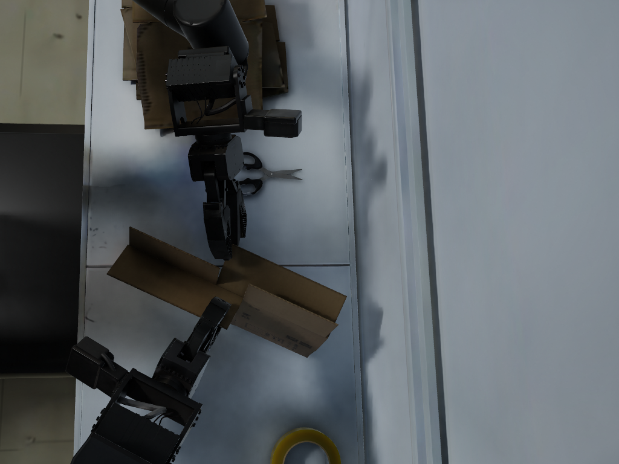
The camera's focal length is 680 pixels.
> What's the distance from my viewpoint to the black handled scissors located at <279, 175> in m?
1.28
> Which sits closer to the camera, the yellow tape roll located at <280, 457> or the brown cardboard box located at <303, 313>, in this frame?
brown cardboard box
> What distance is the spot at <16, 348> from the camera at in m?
1.44
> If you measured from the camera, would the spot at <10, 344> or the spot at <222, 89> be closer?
spot at <222, 89>
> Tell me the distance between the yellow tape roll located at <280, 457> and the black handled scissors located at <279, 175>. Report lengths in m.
0.51
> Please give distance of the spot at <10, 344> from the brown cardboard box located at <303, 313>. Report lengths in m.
0.78
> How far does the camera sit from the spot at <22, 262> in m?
1.47
